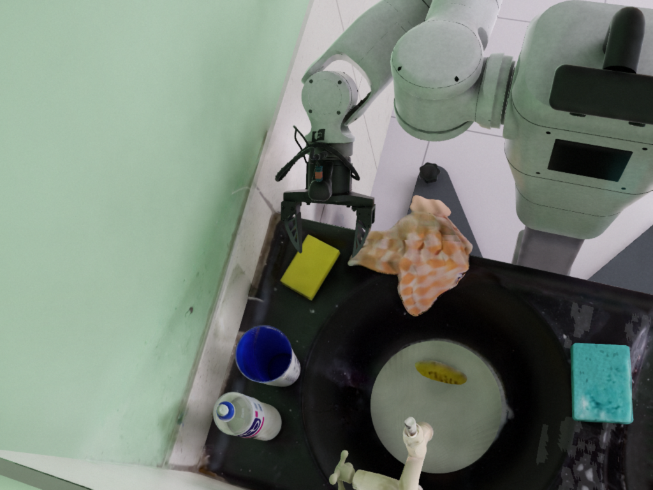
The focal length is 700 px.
Measured in 3D, the distance from the yellow sponge seen at <307, 282> to the detergent bottle seen at <261, 415> is 11 inches.
The distance from the camera to the cream wall tap seen at <413, 438> is 35 inches.
The camera is separated from the orange checked cloth seen at <417, 240> by 51 inches.
